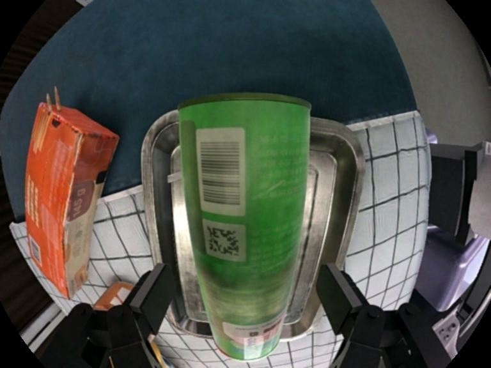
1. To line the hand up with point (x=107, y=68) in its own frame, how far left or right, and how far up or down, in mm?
It's 143 mm left and 163 mm up in the gripper's frame.
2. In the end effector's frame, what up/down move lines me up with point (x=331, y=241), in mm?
It's 11 mm down in the gripper's frame.
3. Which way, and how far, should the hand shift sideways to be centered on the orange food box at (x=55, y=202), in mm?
Around 160 mm left.
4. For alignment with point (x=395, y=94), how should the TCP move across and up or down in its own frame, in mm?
You'd move 158 mm right and 136 mm up.
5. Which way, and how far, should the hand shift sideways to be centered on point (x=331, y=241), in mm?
Around 79 mm right.
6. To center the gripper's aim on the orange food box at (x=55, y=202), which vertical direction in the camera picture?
Nudge it up.
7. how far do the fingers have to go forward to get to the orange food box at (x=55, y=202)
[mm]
Around 6 mm forward.
